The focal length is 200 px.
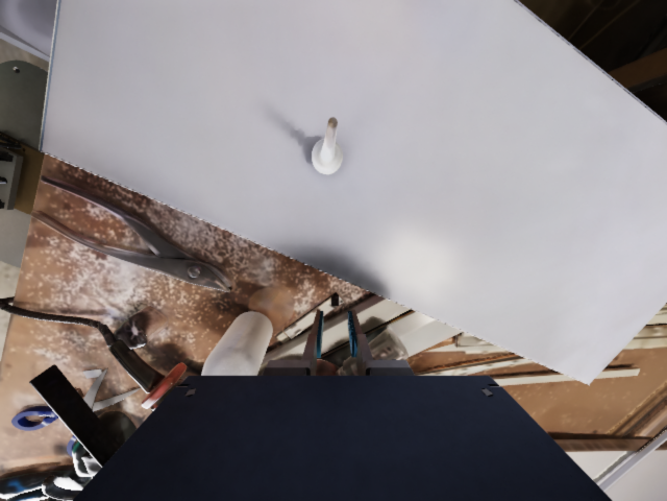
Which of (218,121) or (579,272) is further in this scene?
(579,272)

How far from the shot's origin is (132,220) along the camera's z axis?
20.5 centimetres

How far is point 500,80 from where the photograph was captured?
0.128 metres

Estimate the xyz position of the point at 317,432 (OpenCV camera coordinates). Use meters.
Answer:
(-0.006, 0.070, 0.078)

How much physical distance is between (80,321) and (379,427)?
329mm

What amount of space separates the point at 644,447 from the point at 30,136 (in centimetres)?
141.3

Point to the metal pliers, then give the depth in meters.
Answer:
[162, 263], 0.219 meters

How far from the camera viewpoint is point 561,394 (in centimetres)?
32.9

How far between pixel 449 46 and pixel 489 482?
0.674ft

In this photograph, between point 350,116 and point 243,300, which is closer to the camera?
point 350,116

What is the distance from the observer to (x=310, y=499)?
6.0cm

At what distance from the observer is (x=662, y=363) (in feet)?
1.073

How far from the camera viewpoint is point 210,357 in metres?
0.185

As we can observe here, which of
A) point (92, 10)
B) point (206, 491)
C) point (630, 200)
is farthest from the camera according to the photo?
point (630, 200)

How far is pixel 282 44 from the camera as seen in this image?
4.60 inches

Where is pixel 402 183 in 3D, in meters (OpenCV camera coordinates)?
(0.048, -0.047, 0.141)

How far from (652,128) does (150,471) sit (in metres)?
0.334

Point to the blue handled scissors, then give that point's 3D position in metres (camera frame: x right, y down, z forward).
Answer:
[24,424], at (-0.403, 0.226, 0.263)

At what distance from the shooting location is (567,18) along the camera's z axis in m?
0.865
